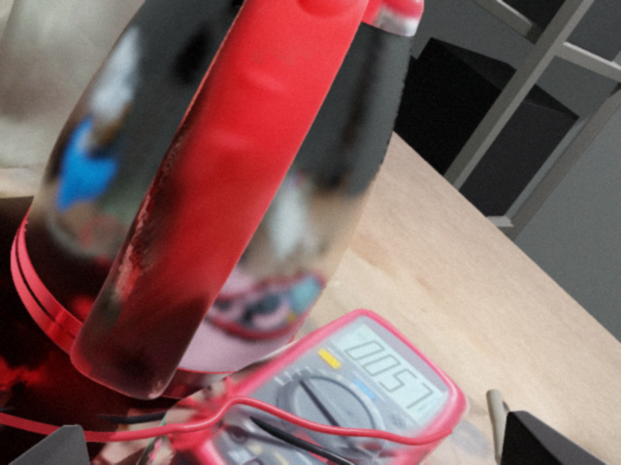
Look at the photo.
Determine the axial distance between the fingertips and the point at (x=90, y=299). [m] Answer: About 0.188 metres.
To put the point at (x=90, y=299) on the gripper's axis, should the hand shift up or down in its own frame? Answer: Move the gripper down.
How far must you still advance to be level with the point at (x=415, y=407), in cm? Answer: 20.6 centimetres forward.
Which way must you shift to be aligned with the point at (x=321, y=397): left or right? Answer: Right.
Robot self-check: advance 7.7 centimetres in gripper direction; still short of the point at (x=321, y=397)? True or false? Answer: true
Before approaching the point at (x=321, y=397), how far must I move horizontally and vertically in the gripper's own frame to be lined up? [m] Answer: It's 0.012 metres right and 0.133 metres down.
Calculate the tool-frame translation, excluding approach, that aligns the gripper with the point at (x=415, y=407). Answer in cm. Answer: It's 6.3 centimetres right and 16.4 centimetres down.
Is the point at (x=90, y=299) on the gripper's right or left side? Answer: The point at (x=90, y=299)? left.
